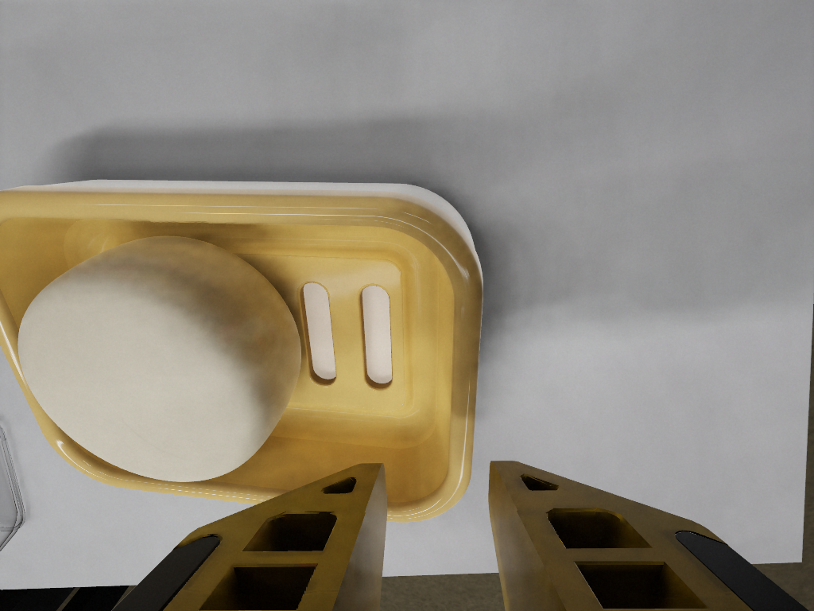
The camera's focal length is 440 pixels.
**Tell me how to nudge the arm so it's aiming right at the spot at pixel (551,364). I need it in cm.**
Right 3.6 cm, up 0.1 cm

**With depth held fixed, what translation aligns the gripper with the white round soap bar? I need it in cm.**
Left 6.9 cm, up 2.0 cm

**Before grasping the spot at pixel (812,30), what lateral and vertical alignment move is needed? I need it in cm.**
Right 7.7 cm, up 8.6 cm

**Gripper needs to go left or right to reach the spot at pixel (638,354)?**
Right

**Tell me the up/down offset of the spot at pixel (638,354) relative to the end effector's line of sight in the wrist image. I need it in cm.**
Up 0.6 cm

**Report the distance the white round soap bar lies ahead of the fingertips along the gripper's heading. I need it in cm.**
About 1.4 cm

